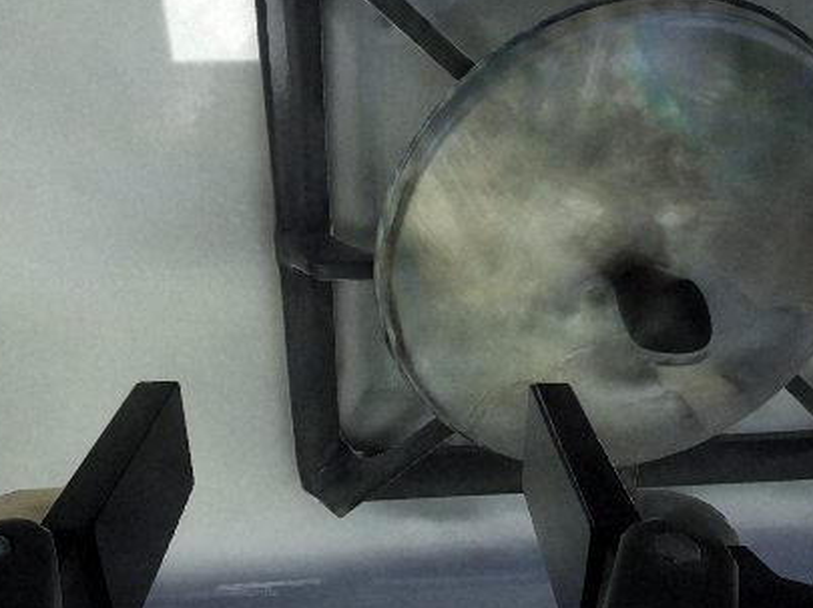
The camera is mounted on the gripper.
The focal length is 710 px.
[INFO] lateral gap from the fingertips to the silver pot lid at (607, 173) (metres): 0.07 right
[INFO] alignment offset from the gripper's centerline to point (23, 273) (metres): 0.12 left, then 0.02 down
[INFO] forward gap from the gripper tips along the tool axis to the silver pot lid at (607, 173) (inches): 4
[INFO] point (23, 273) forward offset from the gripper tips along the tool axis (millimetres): 131
